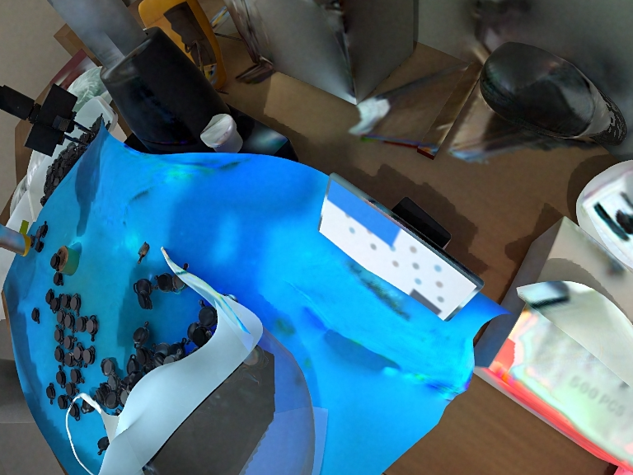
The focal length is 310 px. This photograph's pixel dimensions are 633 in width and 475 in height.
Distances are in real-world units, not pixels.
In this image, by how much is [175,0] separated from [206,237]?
1.453 feet

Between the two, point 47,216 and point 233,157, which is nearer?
point 233,157

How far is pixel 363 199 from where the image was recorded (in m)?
0.250

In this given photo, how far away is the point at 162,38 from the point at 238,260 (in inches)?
12.04

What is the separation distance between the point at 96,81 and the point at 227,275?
0.818 m

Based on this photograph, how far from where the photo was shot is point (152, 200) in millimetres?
356

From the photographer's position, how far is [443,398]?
24.1 cm

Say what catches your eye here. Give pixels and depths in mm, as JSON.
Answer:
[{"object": "short hollow cylinder", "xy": [65, 264], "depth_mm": 382}, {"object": "white grey curved sheet", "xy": [241, 427], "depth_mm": 197}, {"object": "thin rectangular panel", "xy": [376, 250], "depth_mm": 268}]

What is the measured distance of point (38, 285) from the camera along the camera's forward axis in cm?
42.3

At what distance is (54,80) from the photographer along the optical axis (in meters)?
0.792

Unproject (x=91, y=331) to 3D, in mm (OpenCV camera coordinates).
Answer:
(-329, 137, 348)

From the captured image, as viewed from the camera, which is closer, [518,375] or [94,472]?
[518,375]

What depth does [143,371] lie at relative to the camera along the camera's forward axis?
31.4cm

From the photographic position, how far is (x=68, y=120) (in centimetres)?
45.8

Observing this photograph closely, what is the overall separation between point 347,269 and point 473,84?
43.8 centimetres

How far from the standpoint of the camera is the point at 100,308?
368mm

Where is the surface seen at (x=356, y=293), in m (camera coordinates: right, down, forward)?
(0.038, 0.053, 0.284)
